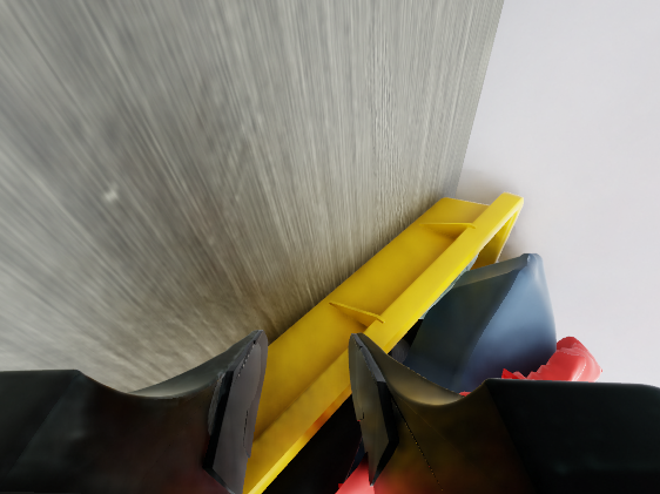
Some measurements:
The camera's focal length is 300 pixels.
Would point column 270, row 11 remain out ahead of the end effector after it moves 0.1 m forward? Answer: no
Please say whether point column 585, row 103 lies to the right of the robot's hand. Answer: yes
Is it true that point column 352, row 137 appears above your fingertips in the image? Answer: yes
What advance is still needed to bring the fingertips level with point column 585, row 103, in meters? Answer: 0.147
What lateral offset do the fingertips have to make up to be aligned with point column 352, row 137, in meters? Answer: 0.020 right
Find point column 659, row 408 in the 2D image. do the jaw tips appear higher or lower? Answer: higher
